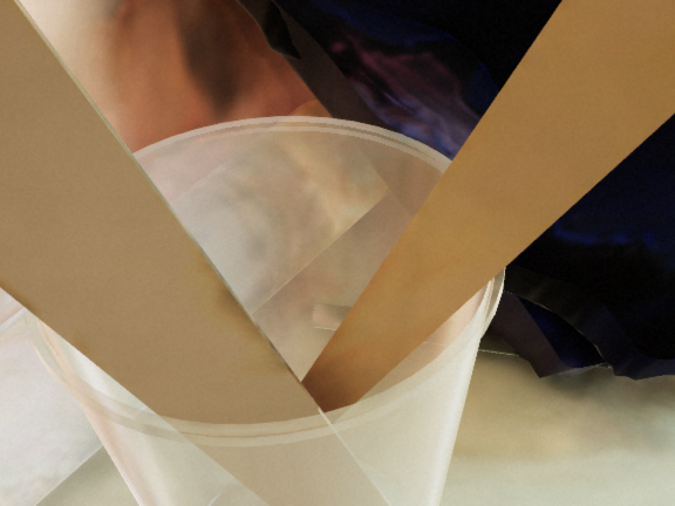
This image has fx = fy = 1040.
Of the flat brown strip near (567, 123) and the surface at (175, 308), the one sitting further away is the surface at (175, 308).
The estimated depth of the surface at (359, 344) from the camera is 23.9 centimeters.
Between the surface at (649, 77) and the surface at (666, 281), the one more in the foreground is the surface at (649, 77).
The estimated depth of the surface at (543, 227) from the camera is 18.5 centimeters.
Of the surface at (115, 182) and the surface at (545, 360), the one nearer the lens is the surface at (115, 182).
